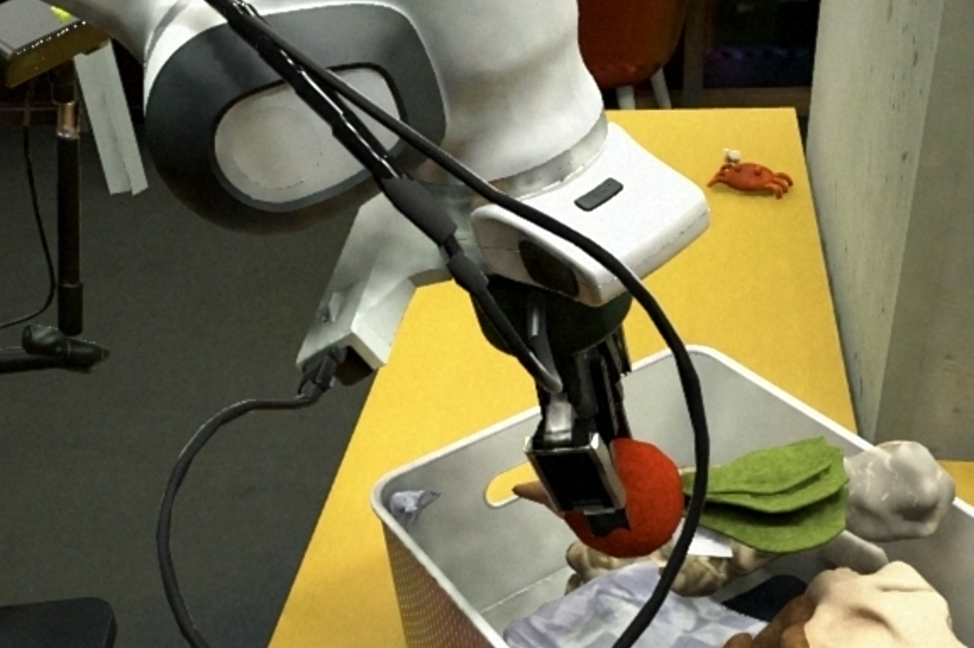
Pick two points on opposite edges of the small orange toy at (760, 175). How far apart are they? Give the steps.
Real span ≈ 9.3 cm
Opposite edges: (720, 168), (792, 181)
Span in pixels = √((792 - 720)² + (181 - 168)²) = 73 px
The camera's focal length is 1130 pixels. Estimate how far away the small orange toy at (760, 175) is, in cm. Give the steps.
Depth = focal length · real span / span in pixels = 1130 · 9.3 / 73 = 144.0 cm
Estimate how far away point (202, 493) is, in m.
2.171
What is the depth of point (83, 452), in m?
2.316
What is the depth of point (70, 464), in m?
2.287
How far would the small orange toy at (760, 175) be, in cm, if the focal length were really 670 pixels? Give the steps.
Depth = focal length · real span / span in pixels = 670 · 9.3 / 73 = 85.4 cm
